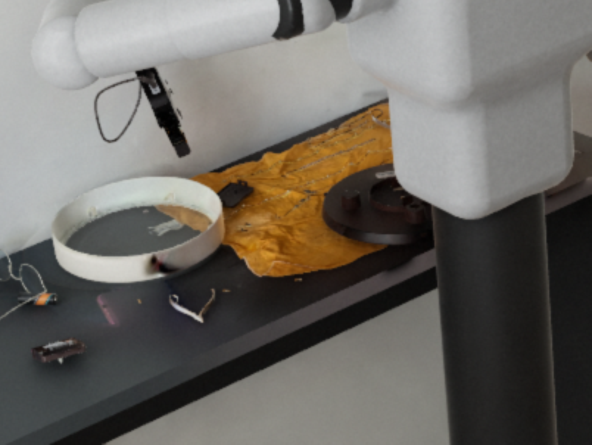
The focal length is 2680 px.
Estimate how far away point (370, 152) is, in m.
3.590
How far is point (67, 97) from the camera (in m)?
3.476
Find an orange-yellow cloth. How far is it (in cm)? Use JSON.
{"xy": [305, 240], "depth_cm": 339.8}
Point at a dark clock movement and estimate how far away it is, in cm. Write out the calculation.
Pixel: (50, 351)
Edge pixels: (33, 358), (85, 345)
Size in pixels = √((85 − 33)² + (358 − 345)²) = 54 px
Actual size ≈ 6.4 cm
Distance = focal length × actual size / size in pixels = 2680 × 6.4 / 54 = 317.6 cm
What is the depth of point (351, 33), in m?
3.001
